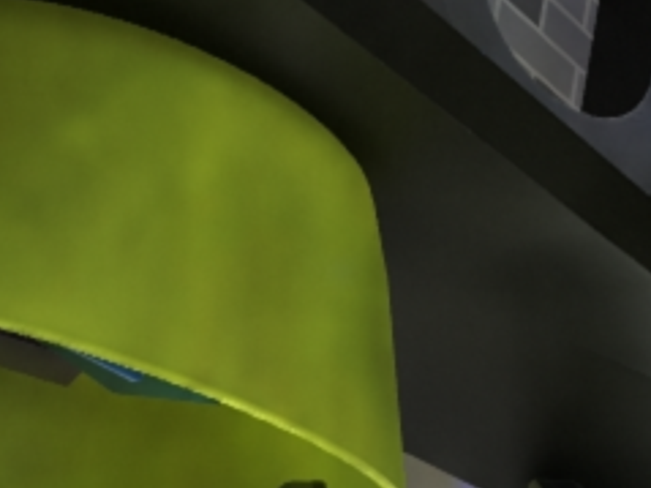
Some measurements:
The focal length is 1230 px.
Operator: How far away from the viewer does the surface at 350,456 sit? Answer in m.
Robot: Approximately 0.146 m.
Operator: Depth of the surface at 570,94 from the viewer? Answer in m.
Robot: Approximately 0.421 m.
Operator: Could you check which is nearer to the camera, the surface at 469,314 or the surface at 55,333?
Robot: The surface at 55,333.
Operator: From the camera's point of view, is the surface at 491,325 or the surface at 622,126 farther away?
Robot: The surface at 622,126.
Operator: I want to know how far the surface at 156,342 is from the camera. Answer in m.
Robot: Approximately 0.131 m.
